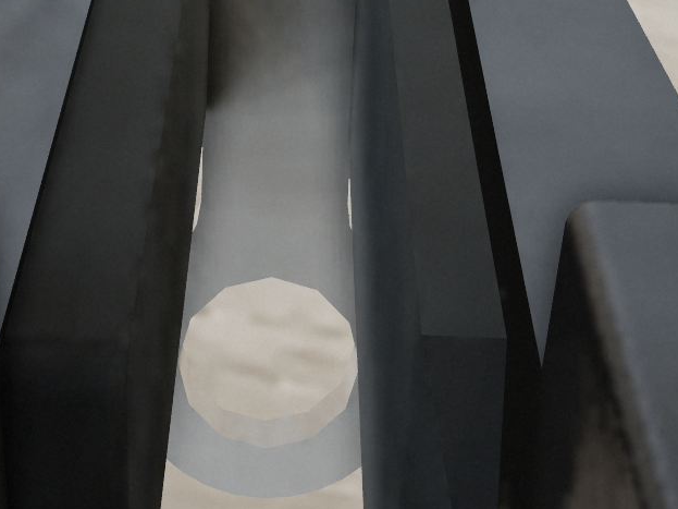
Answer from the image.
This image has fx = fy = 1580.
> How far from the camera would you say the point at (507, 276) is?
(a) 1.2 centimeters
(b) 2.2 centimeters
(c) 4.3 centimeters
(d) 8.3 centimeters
c
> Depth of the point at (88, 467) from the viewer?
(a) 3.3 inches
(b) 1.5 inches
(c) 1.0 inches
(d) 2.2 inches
b
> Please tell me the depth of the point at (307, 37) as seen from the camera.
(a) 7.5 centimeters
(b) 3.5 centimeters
a
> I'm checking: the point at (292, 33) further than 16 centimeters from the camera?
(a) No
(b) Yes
a
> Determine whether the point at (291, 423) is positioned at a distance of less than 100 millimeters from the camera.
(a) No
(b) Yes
b
